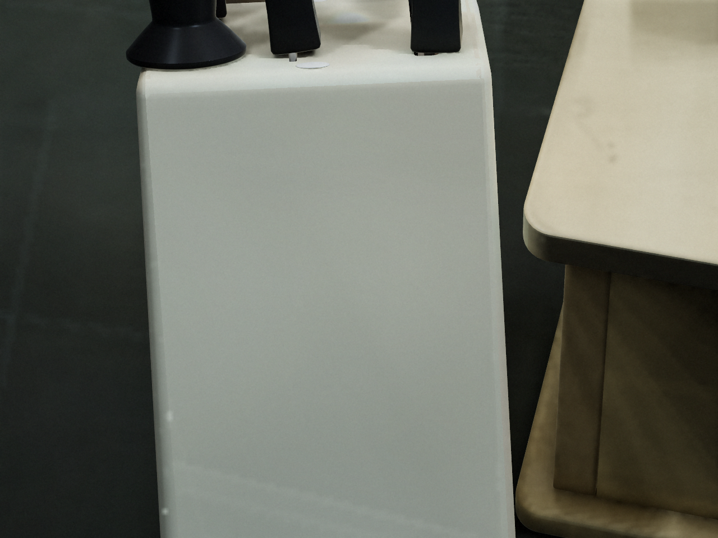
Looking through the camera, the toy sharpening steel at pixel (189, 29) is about 0.501 metres away.
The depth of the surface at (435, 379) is 0.514 metres.
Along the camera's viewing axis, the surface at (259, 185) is 0.501 metres out.
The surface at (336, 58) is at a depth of 0.503 metres.
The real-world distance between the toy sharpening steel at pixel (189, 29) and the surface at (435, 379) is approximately 0.086 metres.
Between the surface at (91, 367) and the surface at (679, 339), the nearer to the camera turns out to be the surface at (679, 339).
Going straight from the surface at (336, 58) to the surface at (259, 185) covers 0.030 metres.
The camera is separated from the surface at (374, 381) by 0.514 metres.
